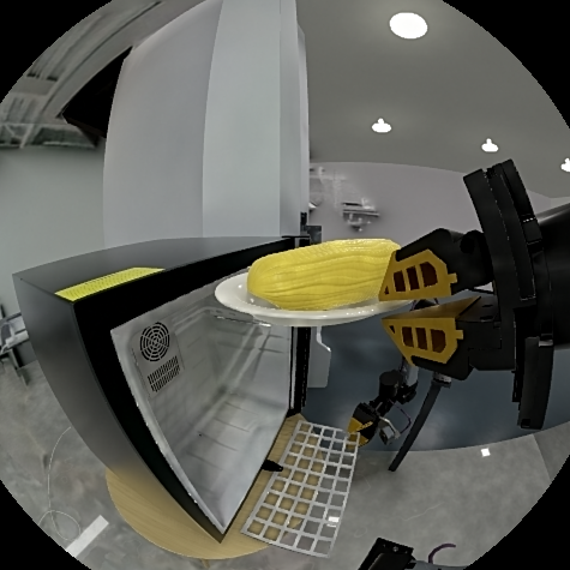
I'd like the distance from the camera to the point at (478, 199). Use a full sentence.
The picture puts the point at (478, 199) at a depth of 2.2 inches.
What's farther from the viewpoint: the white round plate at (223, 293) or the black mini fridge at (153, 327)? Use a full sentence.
Measured from the camera, the farther of the white round plate at (223, 293) and the black mini fridge at (153, 327) is the black mini fridge.
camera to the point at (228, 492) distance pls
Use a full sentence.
The point at (228, 492) appears at a camera distance of 11.9 inches.
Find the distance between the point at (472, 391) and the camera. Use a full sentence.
Seen from the camera, the point at (472, 391) lies at a depth of 55.1 inches.
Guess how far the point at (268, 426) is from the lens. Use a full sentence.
The camera sees the point at (268, 426) at a depth of 19.1 inches.
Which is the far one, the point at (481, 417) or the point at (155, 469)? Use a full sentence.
Seen from the camera, of the point at (481, 417) and the point at (155, 469) the further one is the point at (481, 417).
